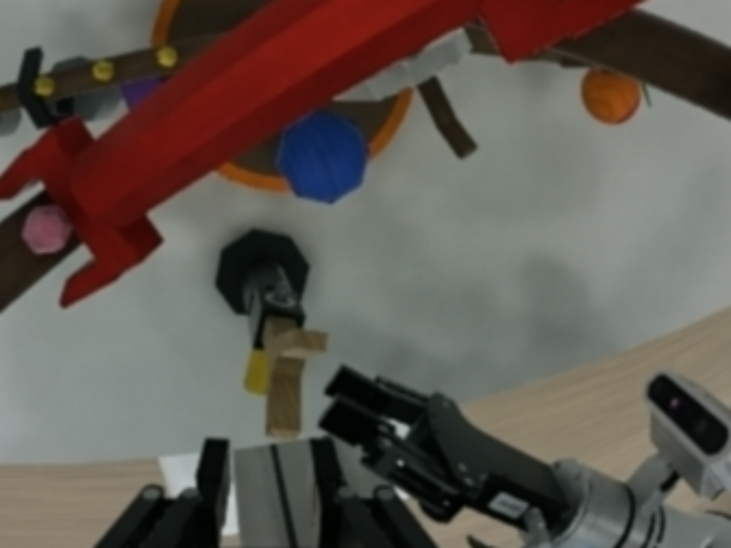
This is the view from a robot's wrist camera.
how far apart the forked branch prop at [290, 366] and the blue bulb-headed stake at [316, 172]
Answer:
7.4cm.
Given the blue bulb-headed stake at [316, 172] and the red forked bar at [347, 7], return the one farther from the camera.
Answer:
The blue bulb-headed stake.
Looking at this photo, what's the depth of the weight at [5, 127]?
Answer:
16.5cm.
